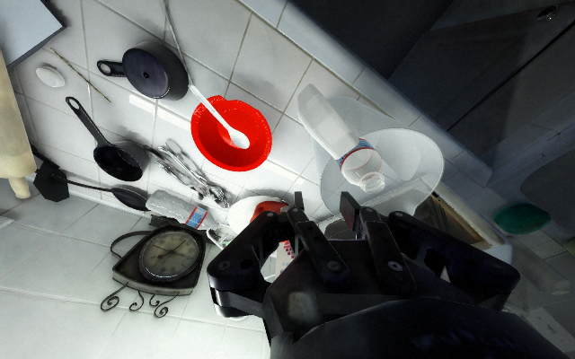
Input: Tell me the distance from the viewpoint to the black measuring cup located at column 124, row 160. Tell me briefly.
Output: Somewhere near 40.1 cm.
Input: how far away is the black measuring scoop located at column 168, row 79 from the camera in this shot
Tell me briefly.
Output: 26.9 cm.
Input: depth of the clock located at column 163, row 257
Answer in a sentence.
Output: That's 42.1 cm.
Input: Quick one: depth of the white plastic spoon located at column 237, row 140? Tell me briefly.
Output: Somewhere near 36.1 cm.
